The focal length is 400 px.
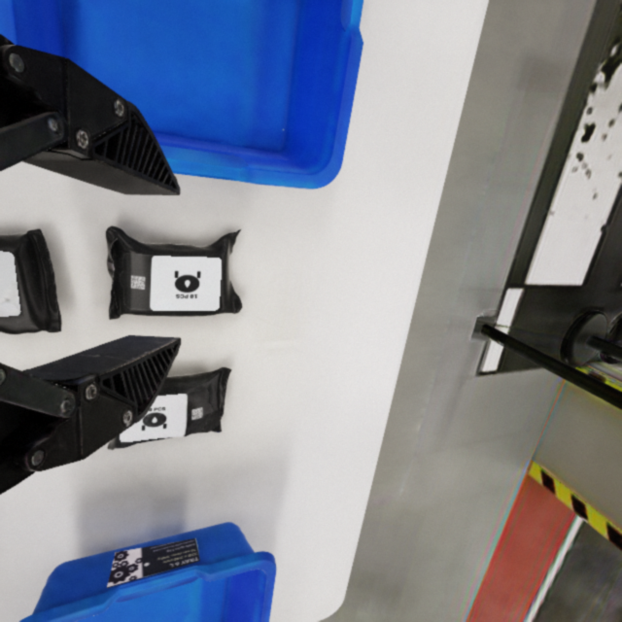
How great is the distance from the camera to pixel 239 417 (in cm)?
49.2

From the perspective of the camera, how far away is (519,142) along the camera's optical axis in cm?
145.8

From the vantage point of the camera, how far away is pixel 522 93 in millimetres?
1385

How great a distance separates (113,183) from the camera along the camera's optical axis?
0.501 ft

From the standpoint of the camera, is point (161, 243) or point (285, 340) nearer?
point (161, 243)

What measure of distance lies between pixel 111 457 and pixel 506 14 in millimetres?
1598

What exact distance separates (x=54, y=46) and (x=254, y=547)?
627mm

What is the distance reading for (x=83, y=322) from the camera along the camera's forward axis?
379 mm

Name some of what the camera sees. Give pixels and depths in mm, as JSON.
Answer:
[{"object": "black package", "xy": [156, 282], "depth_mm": 360}]

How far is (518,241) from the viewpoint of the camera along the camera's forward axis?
5.405 ft

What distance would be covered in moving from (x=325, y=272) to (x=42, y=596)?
416 mm

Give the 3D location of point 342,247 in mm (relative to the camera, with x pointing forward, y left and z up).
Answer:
(461, -37, 74)

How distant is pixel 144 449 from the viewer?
45.6 cm

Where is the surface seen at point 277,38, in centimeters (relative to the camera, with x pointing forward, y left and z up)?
(35.4, 3.0, 24.2)

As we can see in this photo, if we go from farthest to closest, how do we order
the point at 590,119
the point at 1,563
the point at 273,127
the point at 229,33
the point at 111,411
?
the point at 590,119 > the point at 1,563 > the point at 273,127 > the point at 229,33 > the point at 111,411

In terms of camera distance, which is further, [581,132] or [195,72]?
[581,132]

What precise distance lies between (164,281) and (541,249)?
178.5cm

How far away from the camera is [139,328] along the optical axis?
15.83 inches
